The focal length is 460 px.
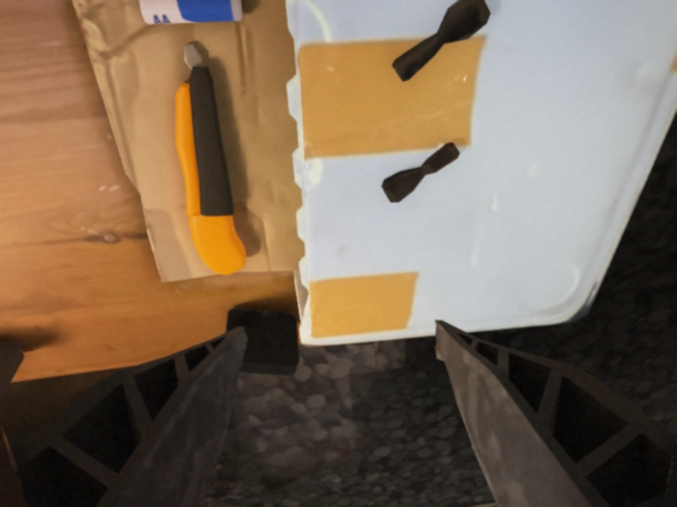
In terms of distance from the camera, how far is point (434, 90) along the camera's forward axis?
0.680 feet

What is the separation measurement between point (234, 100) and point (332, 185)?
0.305 ft

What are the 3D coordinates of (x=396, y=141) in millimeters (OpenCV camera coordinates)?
(28, -54, 220)

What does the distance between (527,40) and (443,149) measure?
5.7cm

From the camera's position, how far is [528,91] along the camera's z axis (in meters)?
0.213

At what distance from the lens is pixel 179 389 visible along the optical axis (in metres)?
0.077

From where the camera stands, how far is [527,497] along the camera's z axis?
0.224ft

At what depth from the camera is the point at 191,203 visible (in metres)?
0.297

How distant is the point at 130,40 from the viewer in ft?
0.798

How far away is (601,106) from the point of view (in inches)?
8.75

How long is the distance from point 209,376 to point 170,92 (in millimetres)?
224

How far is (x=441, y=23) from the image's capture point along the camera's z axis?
0.188 m

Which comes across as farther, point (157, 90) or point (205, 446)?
point (157, 90)

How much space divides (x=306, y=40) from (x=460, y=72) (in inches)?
2.75

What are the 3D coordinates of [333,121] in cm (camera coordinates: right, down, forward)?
(-0.2, -6.1, 21.1)

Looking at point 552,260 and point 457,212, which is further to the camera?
point 552,260

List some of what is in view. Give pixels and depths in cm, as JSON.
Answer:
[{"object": "utility knife", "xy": [200, 104], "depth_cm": 26.1}]

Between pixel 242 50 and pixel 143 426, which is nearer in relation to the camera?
pixel 143 426
